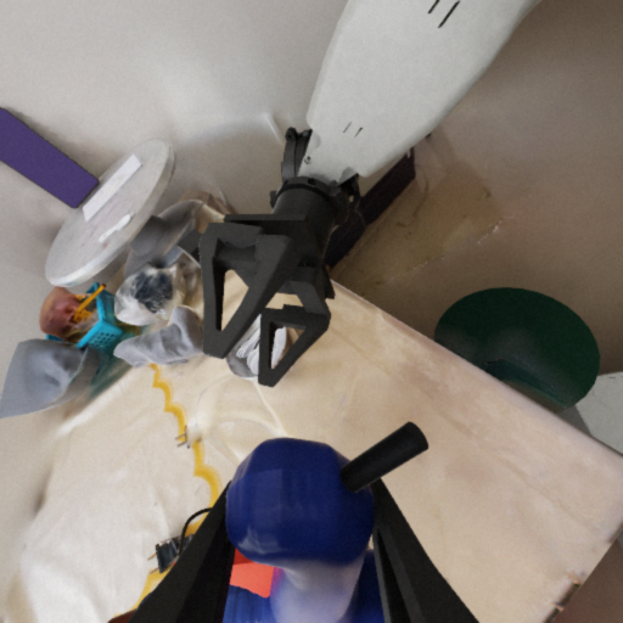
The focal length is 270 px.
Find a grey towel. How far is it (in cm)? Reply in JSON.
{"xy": [181, 343], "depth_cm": 41.7}
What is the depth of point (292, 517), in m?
0.071
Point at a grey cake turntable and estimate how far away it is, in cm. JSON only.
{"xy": [147, 237], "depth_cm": 55.6}
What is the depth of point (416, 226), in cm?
128.8
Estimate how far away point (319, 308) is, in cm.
23.6
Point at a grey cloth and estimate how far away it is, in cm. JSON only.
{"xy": [56, 380], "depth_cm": 47.6}
